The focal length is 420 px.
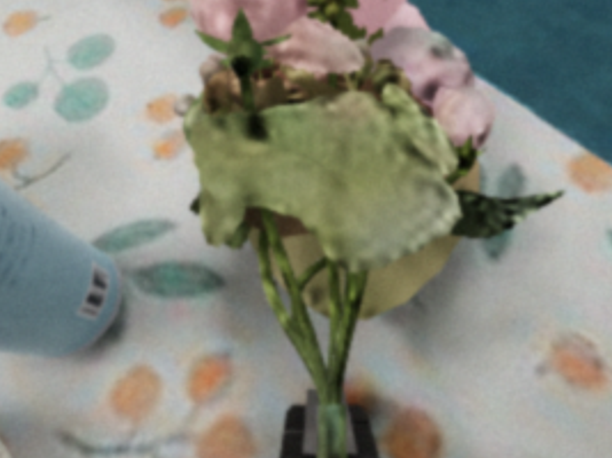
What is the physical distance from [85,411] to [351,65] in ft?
0.576

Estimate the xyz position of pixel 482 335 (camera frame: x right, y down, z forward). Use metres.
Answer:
(0.078, 0.044, 0.192)

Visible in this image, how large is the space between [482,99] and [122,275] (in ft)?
0.579

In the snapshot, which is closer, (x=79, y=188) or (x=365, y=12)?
(x=365, y=12)

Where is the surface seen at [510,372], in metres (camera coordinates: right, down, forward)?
(0.086, 0.058, 0.187)

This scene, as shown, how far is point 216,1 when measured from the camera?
0.330 feet

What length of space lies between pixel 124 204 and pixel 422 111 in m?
0.164

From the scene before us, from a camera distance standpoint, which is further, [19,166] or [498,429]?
[19,166]

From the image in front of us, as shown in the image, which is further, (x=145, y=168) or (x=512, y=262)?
(x=145, y=168)

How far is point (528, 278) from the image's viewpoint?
0.200 m

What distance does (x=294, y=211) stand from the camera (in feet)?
0.353

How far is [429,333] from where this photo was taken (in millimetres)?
193

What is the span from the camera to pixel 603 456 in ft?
0.578

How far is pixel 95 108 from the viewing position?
242 mm

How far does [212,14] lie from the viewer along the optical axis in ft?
0.338

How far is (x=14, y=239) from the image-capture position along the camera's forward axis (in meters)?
0.128

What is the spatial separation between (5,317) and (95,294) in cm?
4.2
